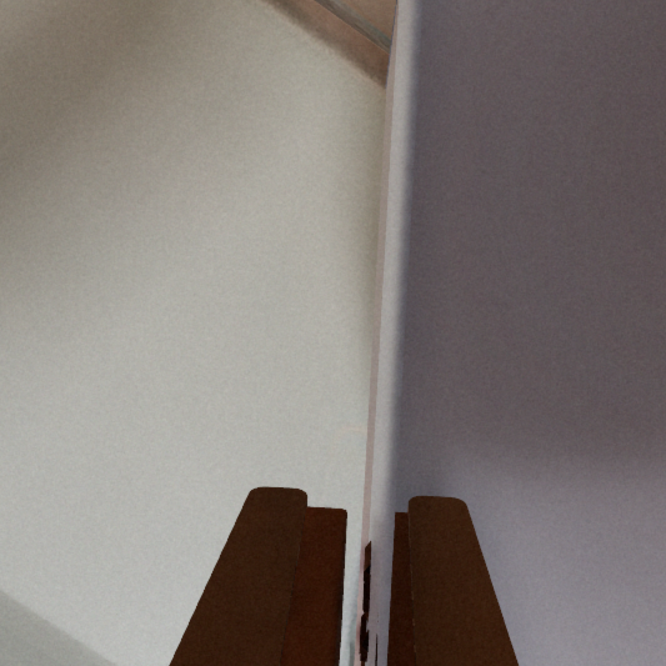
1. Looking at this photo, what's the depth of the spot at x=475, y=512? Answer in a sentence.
The spot at x=475, y=512 sits about 78 mm away.
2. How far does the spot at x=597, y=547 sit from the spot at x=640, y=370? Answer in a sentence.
That's roughly 17 mm.
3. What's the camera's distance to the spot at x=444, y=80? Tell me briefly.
About 82 mm from the camera.
